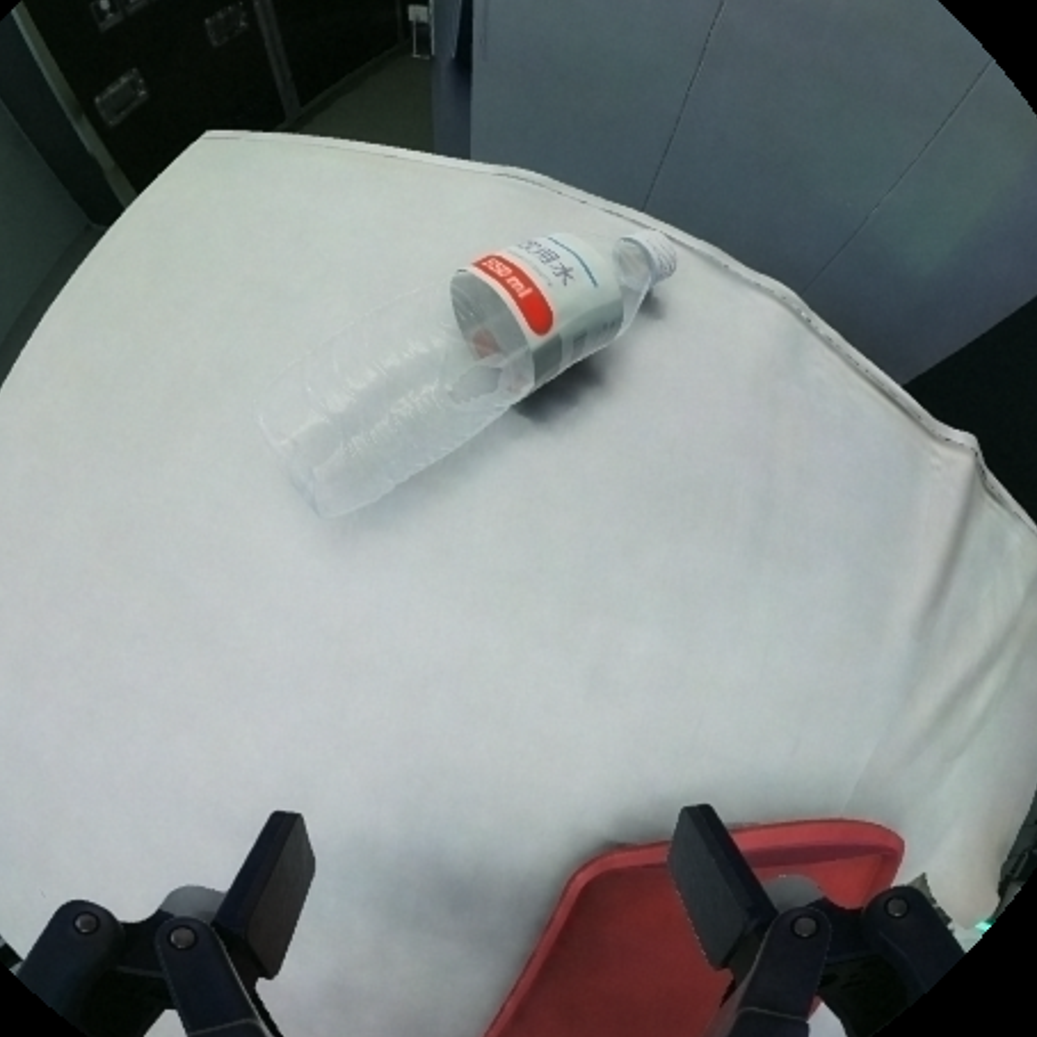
[INFO] the clear plastic bottle seen at (378,396) est. width: 63mm
